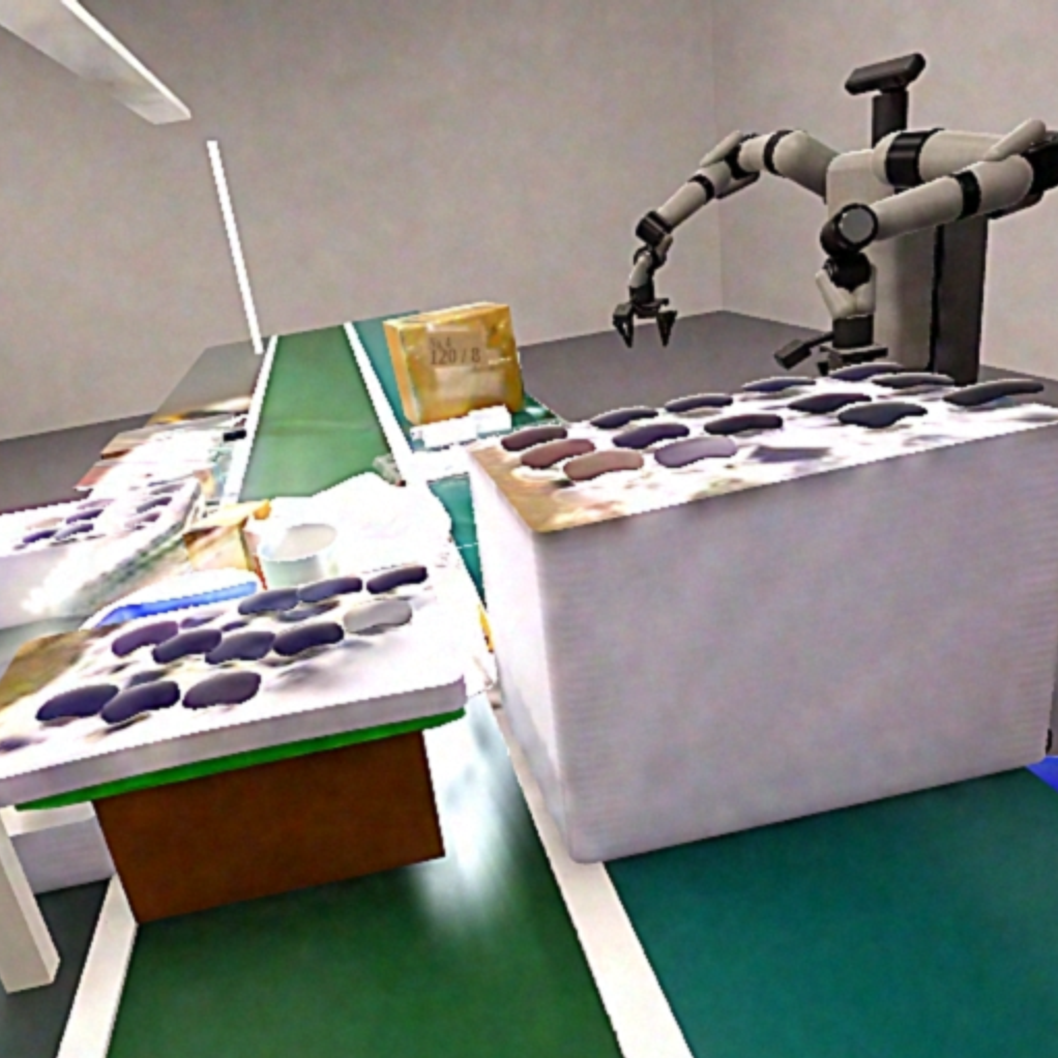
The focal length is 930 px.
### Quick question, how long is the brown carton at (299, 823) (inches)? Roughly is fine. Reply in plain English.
12 inches.

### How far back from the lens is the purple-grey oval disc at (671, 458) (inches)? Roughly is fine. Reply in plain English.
32 inches.

